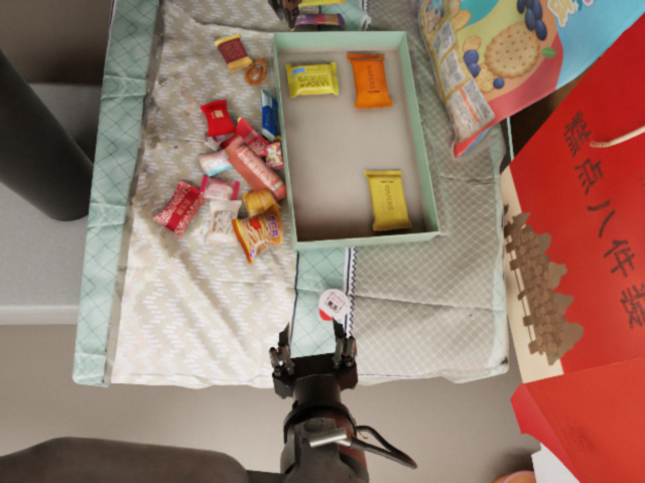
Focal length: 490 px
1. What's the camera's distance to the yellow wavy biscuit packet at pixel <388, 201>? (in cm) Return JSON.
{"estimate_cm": 78.0}
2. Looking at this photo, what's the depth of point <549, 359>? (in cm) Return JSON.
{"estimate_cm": 69.8}
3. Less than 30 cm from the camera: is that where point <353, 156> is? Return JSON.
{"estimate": false}
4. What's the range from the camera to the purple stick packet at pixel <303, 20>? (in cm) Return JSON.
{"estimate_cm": 85.0}
